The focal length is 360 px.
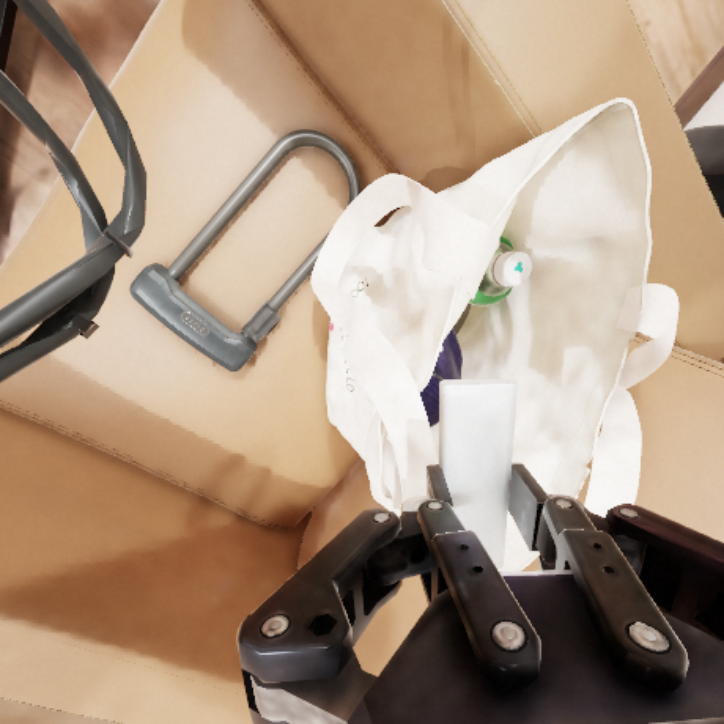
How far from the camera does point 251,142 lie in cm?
47.4

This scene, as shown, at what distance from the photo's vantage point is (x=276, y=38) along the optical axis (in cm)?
47.3

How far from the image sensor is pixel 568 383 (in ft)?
0.98

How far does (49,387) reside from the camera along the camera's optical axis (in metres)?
0.49

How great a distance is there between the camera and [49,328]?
0.10 m

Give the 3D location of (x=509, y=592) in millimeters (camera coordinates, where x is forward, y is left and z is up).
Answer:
(64, -32, -50)

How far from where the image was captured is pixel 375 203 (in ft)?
1.22

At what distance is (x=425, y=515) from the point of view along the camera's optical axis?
10.5cm

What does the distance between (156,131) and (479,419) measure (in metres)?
0.47

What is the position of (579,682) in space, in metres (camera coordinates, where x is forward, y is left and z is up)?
(0.049, -0.039, -0.057)

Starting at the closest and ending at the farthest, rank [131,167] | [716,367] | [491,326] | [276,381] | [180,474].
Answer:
[131,167] → [716,367] → [491,326] → [276,381] → [180,474]

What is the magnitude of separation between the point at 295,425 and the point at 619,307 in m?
0.42

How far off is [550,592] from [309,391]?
0.47 m

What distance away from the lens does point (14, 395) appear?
49.5 cm

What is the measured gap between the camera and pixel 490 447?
14.2 centimetres

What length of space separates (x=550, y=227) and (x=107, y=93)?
31.0 cm

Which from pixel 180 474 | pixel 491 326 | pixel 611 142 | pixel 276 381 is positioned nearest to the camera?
pixel 611 142

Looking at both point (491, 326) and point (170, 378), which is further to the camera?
point (170, 378)

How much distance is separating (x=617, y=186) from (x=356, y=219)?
0.23 metres

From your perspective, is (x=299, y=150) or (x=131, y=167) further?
(x=299, y=150)

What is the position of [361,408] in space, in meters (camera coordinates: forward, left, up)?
(0.464, -0.007, -0.073)

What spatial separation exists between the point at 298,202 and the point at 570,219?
311 millimetres

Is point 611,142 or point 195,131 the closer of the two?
point 611,142
